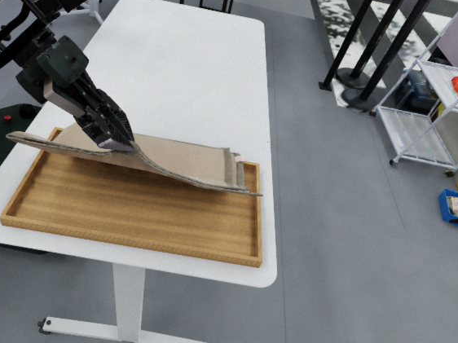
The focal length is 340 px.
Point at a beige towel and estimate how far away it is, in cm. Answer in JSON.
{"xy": [224, 171], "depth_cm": 73.6}
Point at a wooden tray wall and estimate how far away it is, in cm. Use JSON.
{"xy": [122, 238], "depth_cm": 63.0}
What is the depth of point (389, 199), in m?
1.994
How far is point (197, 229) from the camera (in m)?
0.688
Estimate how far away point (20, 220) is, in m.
0.623
